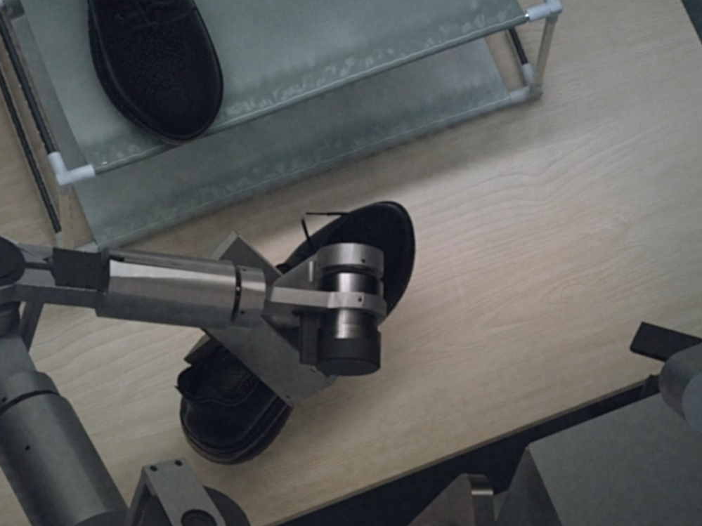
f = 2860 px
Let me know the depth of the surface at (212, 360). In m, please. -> I'd say 2.44 metres.
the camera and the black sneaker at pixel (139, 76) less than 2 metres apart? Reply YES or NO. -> NO
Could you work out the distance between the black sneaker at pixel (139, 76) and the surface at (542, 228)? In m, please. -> Close to 0.45 metres.
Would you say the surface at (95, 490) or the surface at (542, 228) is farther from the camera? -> Looks like the surface at (542, 228).
